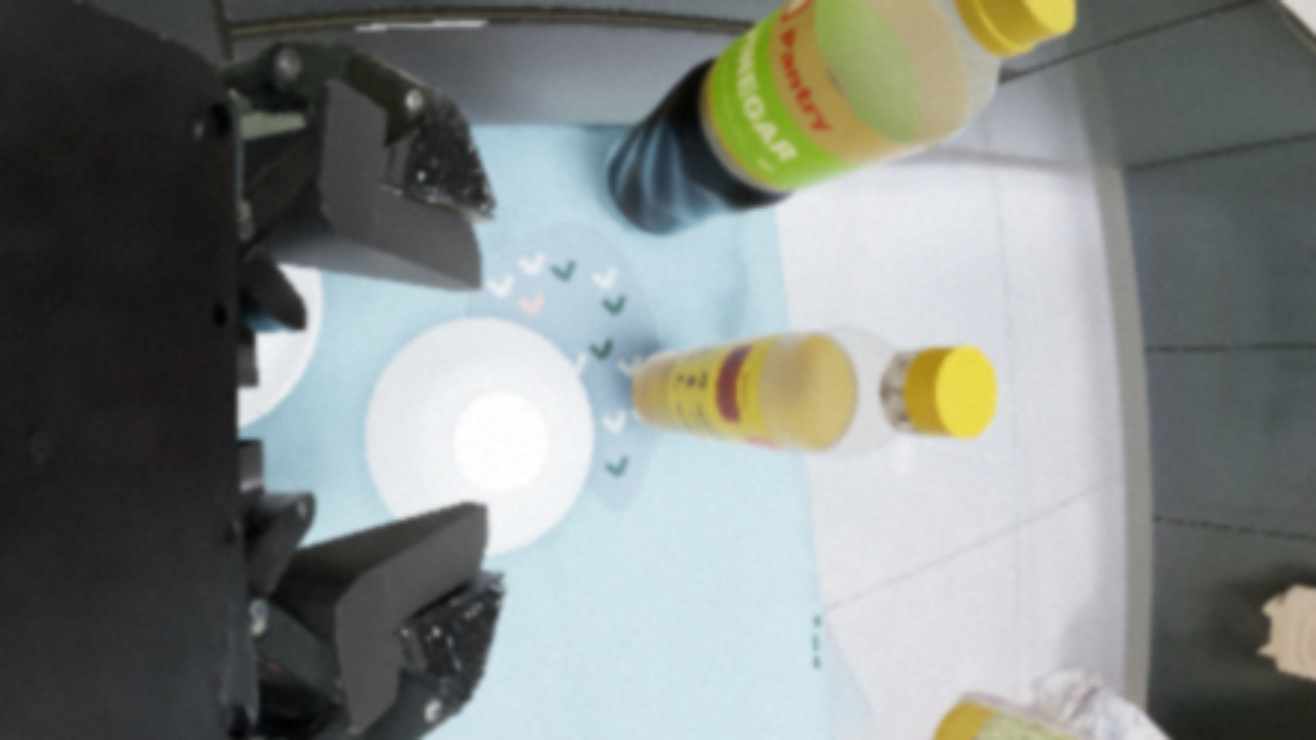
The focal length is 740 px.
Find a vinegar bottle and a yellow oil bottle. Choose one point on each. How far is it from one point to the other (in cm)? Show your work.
Vinegar bottle: pixel (821, 114), depth ≈ 21.1 cm
Yellow oil bottle: pixel (824, 372), depth ≈ 23.2 cm
Gap in the image plane ≈ 7.8 cm
Depth gap = 23.2 - 21.1 = 2.1 cm
Total distance = √(gap in the image plane² + depth gap²) = √(7.8² + 2.1²) = 8.1 cm
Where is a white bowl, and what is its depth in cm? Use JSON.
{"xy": [432, 447], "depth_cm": 28.0}
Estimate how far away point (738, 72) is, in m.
0.232
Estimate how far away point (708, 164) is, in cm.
27.2
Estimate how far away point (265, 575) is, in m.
0.093
